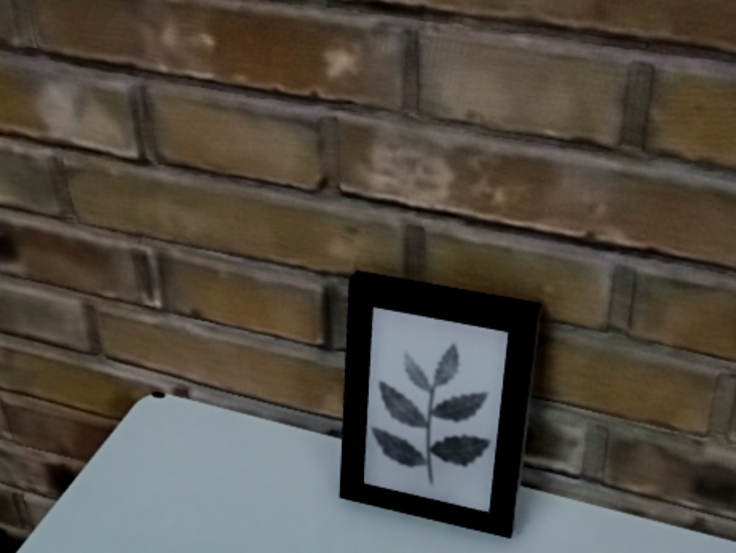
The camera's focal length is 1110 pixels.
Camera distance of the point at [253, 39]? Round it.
61 cm
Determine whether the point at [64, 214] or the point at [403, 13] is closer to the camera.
The point at [403, 13]
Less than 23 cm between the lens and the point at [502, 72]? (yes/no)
No
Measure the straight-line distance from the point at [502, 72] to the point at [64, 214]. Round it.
34 cm
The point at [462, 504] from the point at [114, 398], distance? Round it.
29 cm
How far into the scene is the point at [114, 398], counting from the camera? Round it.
84 cm
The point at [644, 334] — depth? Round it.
62 cm
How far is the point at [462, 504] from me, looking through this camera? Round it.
69 cm
